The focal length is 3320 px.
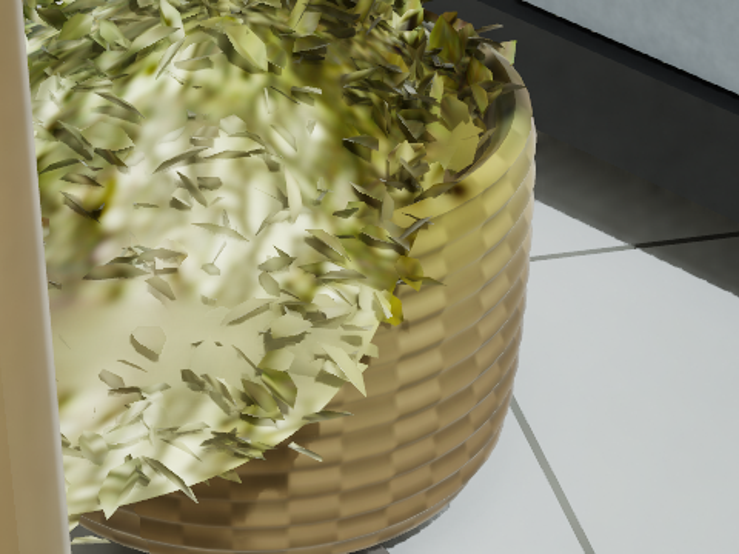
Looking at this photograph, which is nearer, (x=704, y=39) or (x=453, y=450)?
(x=453, y=450)

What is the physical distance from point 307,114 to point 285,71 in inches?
0.62

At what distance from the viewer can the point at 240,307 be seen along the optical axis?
2.922ft

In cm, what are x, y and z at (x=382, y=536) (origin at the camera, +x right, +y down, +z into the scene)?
(0.4, 7.9, 101.2)

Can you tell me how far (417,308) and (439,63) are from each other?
0.089 metres

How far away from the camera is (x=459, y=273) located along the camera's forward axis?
96.5 cm

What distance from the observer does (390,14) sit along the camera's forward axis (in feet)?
3.275

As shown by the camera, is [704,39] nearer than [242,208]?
No

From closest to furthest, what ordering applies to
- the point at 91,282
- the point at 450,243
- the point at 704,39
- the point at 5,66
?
the point at 5,66
the point at 91,282
the point at 450,243
the point at 704,39

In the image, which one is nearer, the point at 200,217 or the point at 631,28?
the point at 200,217

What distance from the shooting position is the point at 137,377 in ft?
2.848

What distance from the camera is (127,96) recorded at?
937mm

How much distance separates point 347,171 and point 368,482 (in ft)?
0.330

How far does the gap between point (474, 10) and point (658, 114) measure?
0.268 ft

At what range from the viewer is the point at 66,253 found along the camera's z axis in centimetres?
89.6

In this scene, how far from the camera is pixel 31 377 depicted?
68.5 centimetres

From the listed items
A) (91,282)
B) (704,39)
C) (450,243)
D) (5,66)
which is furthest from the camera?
(704,39)

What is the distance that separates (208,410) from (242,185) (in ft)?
0.280

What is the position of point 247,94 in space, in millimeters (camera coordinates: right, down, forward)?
(-35, -52, 944)

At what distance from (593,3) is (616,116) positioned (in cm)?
3.9

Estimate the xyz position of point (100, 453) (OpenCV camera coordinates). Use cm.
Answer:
(-6.8, 4.5, 84.1)

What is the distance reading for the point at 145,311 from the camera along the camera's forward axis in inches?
34.85

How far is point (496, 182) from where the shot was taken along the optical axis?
37.97 inches
